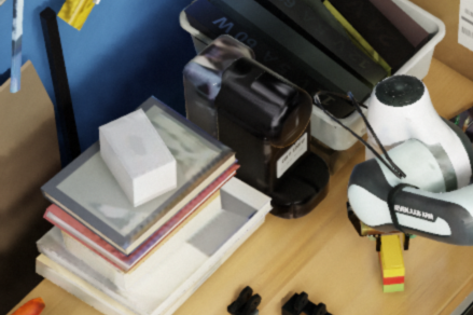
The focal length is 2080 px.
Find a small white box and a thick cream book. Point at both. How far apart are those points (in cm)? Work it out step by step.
Small white box: at (139, 141), depth ≈ 302.5 cm
Thick cream book: at (89, 257), depth ≈ 306.5 cm
Gap in the image plane ≈ 18.8 cm
Depth gap = 306.5 − 302.5 = 4.0 cm
Total distance = √(gap in the image plane² + depth gap²) = √(18.8² + 4.0²) = 19.2 cm
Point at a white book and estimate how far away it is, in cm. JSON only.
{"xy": [195, 263], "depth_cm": 309.5}
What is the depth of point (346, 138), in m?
3.231
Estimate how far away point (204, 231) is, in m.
3.137
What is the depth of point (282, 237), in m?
3.206
